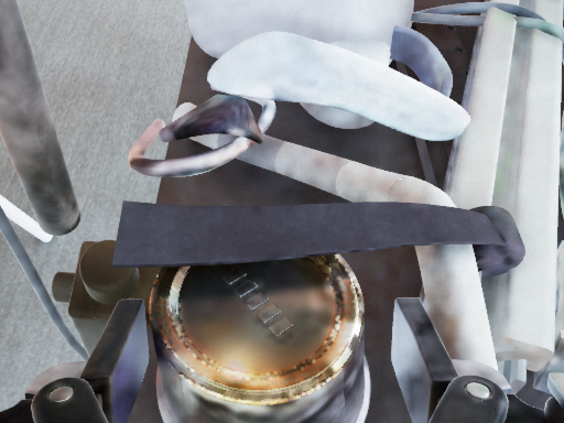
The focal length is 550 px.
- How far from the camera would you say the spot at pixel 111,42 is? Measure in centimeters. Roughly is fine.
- approximately 174 cm
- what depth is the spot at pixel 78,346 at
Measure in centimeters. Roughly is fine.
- approximately 32 cm
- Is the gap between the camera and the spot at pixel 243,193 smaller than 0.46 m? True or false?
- true
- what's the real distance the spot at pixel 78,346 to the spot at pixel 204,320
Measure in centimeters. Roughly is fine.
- approximately 20 cm
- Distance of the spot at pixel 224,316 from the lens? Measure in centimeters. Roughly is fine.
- approximately 15 cm
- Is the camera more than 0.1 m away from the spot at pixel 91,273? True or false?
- true
